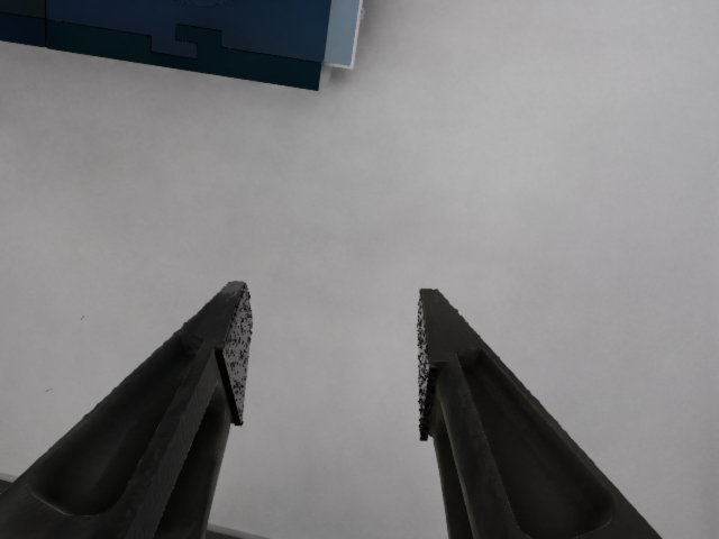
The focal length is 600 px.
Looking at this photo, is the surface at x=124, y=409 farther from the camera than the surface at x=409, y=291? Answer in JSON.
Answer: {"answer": false}
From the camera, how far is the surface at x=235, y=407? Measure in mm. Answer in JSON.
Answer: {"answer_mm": 112}
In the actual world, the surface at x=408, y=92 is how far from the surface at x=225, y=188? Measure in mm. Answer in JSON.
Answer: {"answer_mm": 106}
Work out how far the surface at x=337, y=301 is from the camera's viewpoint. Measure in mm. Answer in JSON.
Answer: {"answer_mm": 331}
